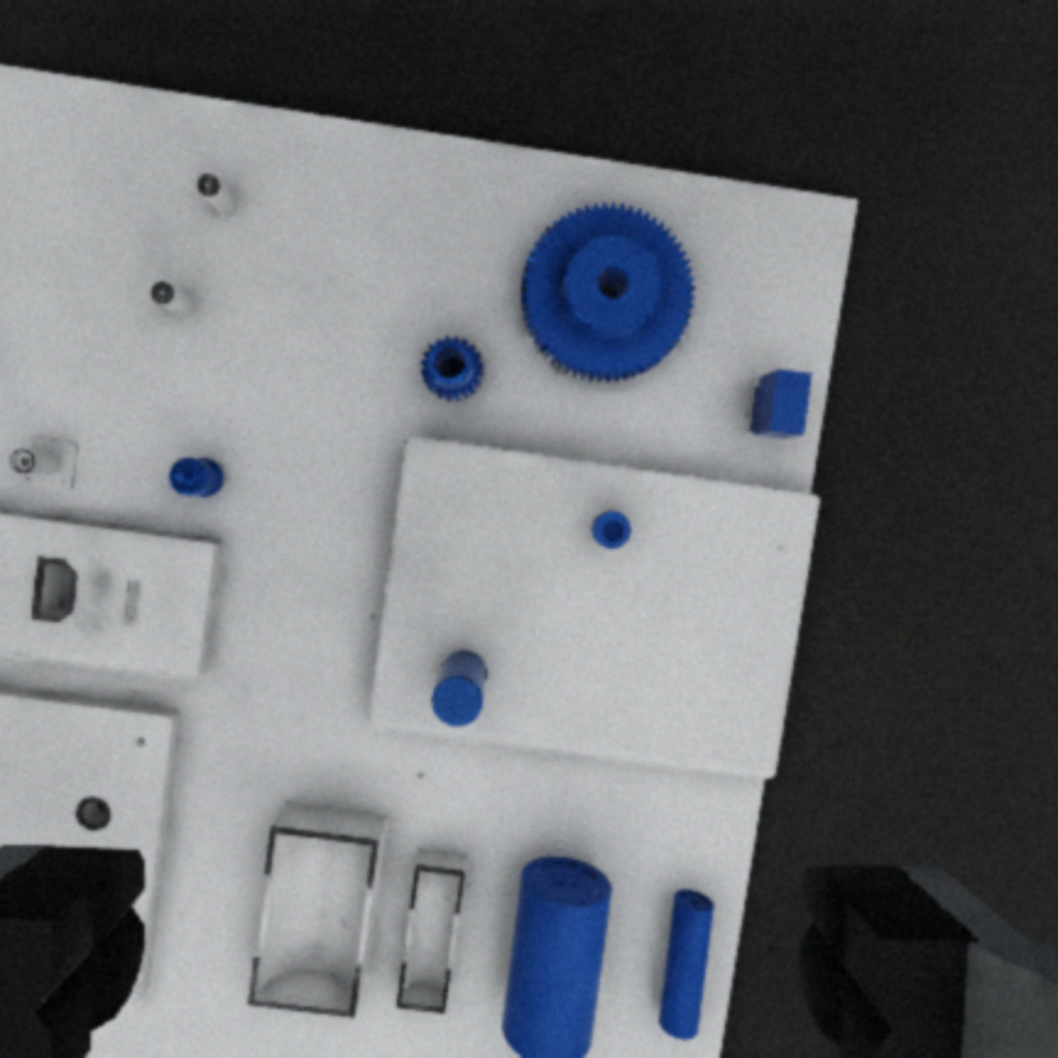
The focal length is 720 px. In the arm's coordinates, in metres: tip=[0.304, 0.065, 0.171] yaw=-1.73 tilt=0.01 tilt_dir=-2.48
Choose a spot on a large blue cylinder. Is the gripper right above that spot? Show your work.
Large blue cylinder: at (571, 985)
Going straight down, the gripper lands at: (492, 633)
Gap right in the image ≈ 0.031 m
Gap up in the image ≈ -0.118 m
Image right, in the arm's axes = (cos(yaw), sin(yaw)) = (cos(-1.73), sin(-1.73)) = (-0.159, -0.987)
Image up, in the arm's axes = (-sin(yaw), cos(yaw)) = (0.987, -0.159)
Move = gap right * image right + gap up * image up = 0.031 * (-0.159, -0.987) + (-0.118) * (0.987, -0.159) = (-0.121, -0.012) m
Goal = tip + move = (0.304, 0.065) + (-0.121, -0.012) = (0.183, 0.053) m
Length of the move = sqrt((-0.121)^2 + (-0.012)^2) = 0.122 m
Lined up (within 0.02 m)? 0.122 >= 0.02, so no
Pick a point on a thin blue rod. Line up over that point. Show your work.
Thin blue rod: at (684, 922)
Going straight down, the gripper lands at: (492, 633)
Gap right in the image ≈ 0.075 m
Gap up in the image ≈ -0.105 m
Image right, in the arm's axes = (cos(yaw), sin(yaw)) = (cos(-1.73), sin(-1.73)) = (-0.159, -0.987)
Image up, in the arm's axes = (-sin(yaw), cos(yaw)) = (0.987, -0.159)
Move = gap right * image right + gap up * image up = 0.075 * (-0.159, -0.987) + (-0.105) * (0.987, -0.159) = (-0.116, -0.057) m
Goal = tip + move = (0.304, 0.065) + (-0.116, -0.057) = (0.188, 0.008) m
Length of the move = sqrt((-0.116)^2 + (-0.057)^2) = 0.129 m
Lined up before moving (within 0.02 m)? 0.129 >= 0.02, so no
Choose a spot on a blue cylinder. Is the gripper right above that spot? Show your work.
Blue cylinder: at (454, 699)
Going straight down, the gripper lands at: (492, 633)
Gap right in the image ≈ -0.011 m
Gap up in the image ≈ -0.014 m
Image right, in the arm's axes = (cos(yaw), sin(yaw)) = (cos(-1.73), sin(-1.73)) = (-0.159, -0.987)
Image up, in the arm's axes = (-sin(yaw), cos(yaw)) = (0.987, -0.159)
Move = gap right * image right + gap up * image up = -0.011 * (-0.159, -0.987) + (-0.014) * (0.987, -0.159) = (-0.012, 0.013) m
Goal = tip + move = (0.304, 0.065) + (-0.012, 0.013) = (0.292, 0.078) m
Length of the move = sqrt((-0.012)^2 + 0.013^2) = 0.018 m
Lined up (within 0.02 m)? 0.018 < 0.02, so yes
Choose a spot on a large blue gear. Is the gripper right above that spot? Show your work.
Large blue gear: at (564, 251)
Going straight down, the gripper lands at: (492, 633)
Gap right in the image ≈ 0.021 m
Gap up in the image ≈ 0.138 m
Image right, in the arm's axes = (cos(yaw), sin(yaw)) = (cos(-1.73), sin(-1.73)) = (-0.159, -0.987)
Image up, in the arm's axes = (-sin(yaw), cos(yaw)) = (0.987, -0.159)
Move = gap right * image right + gap up * image up = 0.021 * (-0.159, -0.987) + 0.138 * (0.987, -0.159) = (0.133, -0.043) m
Goal = tip + move = (0.304, 0.065) + (0.133, -0.043) = (0.437, 0.022) m
Length of the move = sqrt(0.133^2 + (-0.043)^2) = 0.140 m
Lined up (within 0.02 m)? 0.140 >= 0.02, so no
